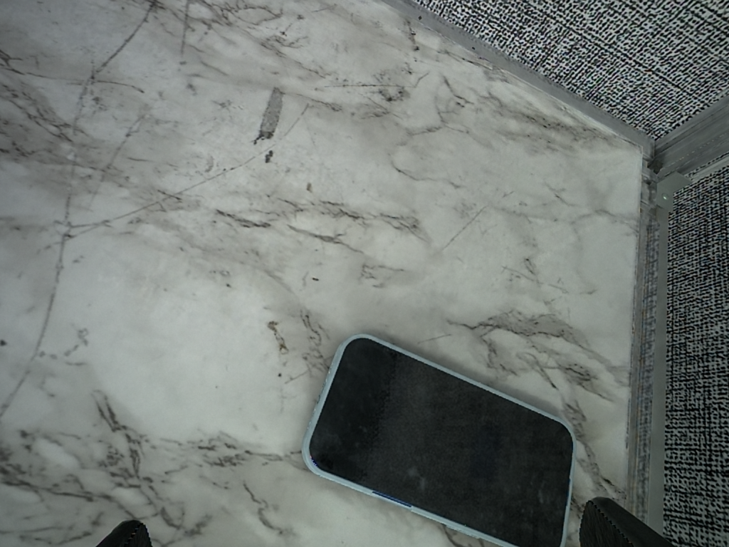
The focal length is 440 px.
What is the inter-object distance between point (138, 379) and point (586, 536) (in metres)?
0.192

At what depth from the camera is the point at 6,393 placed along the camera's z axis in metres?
0.189

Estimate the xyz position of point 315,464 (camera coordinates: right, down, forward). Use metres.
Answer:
(-0.024, 0.091, 0.209)

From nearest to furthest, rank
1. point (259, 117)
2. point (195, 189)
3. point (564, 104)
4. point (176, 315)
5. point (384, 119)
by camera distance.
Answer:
point (176, 315)
point (195, 189)
point (259, 117)
point (384, 119)
point (564, 104)

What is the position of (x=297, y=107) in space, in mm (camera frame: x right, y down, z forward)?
(-44, -109, 286)

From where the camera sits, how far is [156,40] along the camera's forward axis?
0.270 meters

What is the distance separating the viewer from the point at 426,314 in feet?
0.871

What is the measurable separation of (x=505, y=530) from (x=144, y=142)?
28.4 cm

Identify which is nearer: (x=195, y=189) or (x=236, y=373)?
(x=236, y=373)

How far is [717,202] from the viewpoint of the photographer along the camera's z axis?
38.2 cm

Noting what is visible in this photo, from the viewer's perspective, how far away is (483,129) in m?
0.332

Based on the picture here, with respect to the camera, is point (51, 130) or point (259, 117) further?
point (259, 117)

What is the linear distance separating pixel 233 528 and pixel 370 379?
9.3cm

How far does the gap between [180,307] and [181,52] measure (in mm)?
164

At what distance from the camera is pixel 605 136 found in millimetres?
375

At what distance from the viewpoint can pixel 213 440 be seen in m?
0.208

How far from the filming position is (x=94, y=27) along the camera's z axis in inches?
10.22
